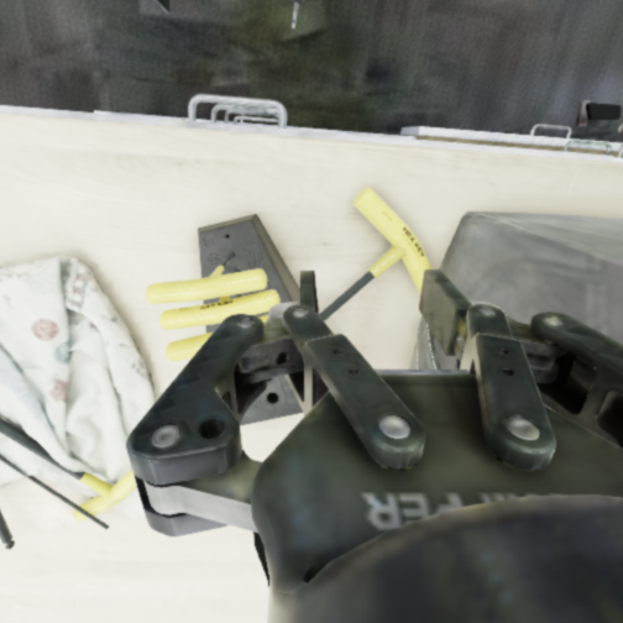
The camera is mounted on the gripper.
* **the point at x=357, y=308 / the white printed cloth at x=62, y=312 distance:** 11.1 inches
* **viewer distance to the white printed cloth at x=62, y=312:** 12.7 inches
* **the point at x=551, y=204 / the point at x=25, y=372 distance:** 20.8 inches
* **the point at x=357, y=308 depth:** 14.4 inches
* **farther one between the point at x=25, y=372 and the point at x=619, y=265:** the point at x=25, y=372
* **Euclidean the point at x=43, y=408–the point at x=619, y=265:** 19.6 inches
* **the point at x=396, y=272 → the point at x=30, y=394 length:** 15.4 inches
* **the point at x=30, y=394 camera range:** 14.1 inches
